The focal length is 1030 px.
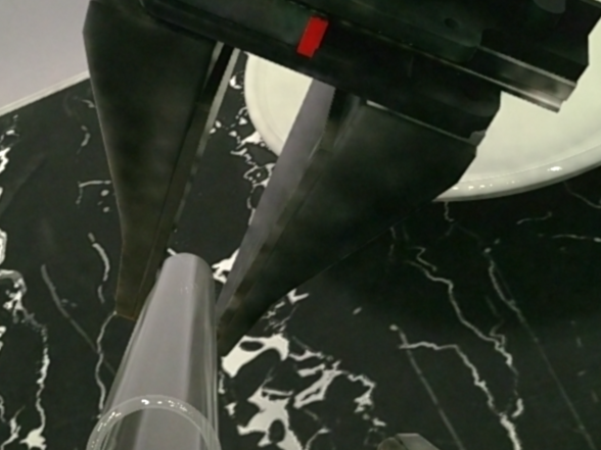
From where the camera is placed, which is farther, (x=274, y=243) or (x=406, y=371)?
(x=406, y=371)

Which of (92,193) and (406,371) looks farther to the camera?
(92,193)

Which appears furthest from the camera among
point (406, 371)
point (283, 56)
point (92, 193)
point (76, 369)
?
point (92, 193)

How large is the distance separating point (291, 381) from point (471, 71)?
23.3cm

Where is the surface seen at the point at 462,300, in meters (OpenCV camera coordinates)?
(0.060, 0.028, 0.385)

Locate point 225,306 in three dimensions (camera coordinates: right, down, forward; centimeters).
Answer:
(-1.5, 1.7, 20.9)

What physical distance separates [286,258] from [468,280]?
208 millimetres

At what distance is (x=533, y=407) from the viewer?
0.344 m

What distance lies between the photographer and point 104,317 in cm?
43.7

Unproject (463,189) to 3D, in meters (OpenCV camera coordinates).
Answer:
(0.057, -0.013, 0.364)

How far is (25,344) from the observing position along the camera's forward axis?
0.441 metres

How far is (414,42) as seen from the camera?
0.157 metres

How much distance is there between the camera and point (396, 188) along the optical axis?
0.577 ft

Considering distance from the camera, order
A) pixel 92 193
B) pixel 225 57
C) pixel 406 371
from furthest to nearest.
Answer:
pixel 92 193
pixel 406 371
pixel 225 57

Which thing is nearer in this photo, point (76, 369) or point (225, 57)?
point (225, 57)

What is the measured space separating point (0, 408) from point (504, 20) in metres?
0.318

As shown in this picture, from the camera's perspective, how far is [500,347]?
1.197ft

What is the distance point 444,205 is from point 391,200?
24.7cm

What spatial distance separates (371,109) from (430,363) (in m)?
0.216

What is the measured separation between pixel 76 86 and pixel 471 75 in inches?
17.46

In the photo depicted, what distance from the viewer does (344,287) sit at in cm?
40.7

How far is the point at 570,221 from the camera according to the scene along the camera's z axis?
39.5 cm

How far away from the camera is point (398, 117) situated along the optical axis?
6.59 inches
